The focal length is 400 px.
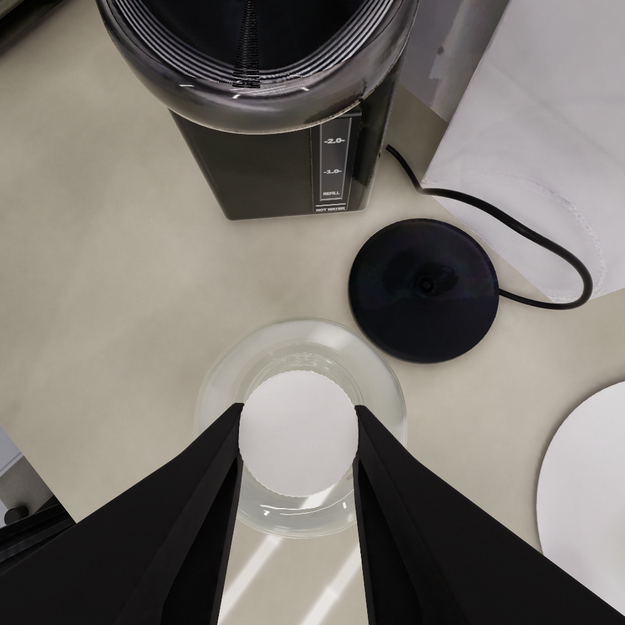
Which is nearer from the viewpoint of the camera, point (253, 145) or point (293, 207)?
point (253, 145)

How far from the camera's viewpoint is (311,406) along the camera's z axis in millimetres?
104

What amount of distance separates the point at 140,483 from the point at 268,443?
3.9 cm

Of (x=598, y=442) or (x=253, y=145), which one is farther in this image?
(x=598, y=442)

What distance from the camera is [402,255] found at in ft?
1.401

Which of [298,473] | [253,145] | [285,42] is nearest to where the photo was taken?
[298,473]

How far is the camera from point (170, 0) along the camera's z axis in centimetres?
17.7

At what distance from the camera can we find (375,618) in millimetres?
83

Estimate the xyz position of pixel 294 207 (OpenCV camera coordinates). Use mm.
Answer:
(-19, -114, 428)

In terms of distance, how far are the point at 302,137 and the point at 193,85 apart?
5.75 inches

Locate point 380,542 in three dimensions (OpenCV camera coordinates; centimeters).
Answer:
(1.6, 5.3, 9.2)

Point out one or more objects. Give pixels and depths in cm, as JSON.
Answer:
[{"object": "white bottle cap", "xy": [298, 430], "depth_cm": 10.3}, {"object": "black cord", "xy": [527, 233], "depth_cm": 27.7}]

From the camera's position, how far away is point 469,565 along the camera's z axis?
0.165 ft

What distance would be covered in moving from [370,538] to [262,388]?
44 millimetres

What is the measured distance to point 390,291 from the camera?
41.9 cm

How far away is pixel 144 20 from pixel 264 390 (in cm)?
18.3

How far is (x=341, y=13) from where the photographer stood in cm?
17.6

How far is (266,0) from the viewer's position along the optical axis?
0.570 ft
